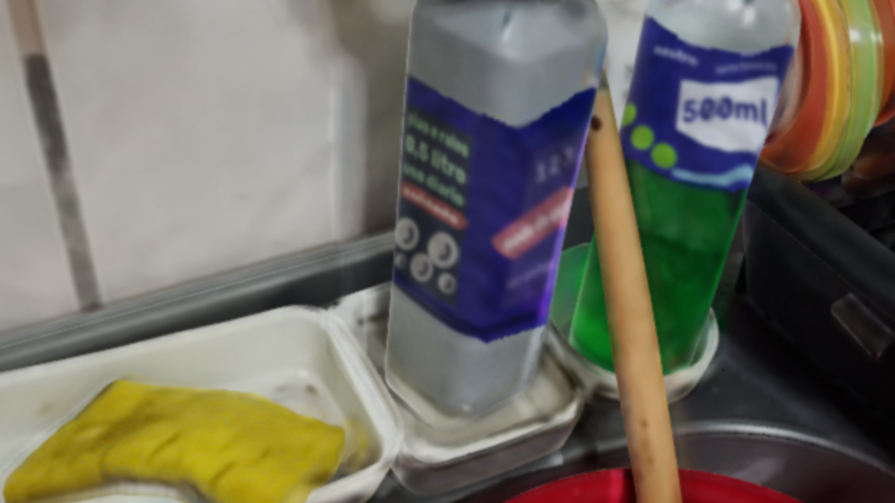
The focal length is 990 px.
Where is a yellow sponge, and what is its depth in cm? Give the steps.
Position in the image: (125, 424)
Endpoints: (40, 444), (333, 475)
Apparent size = √((333 − 40)² + (475 − 444)²) = 295 px
Real size ≈ 11.1 cm
Depth = focal length × real size ÷ apparent size = 990 × 11.1 ÷ 295 = 37.3 cm
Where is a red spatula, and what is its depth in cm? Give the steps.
Position in the image: (637, 372)
Endpoints: (610, 338), (656, 330)
Apparent size = √((656 − 610)² + (338 − 330)²) = 47 px
Real size ≈ 1.9 cm
Depth = focal length × real size ÷ apparent size = 990 × 1.9 ÷ 47 = 40.0 cm
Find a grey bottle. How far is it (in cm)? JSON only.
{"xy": [477, 59], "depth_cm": 33.3}
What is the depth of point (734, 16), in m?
0.355
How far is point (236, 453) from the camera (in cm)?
37.6
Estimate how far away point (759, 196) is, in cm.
45.3
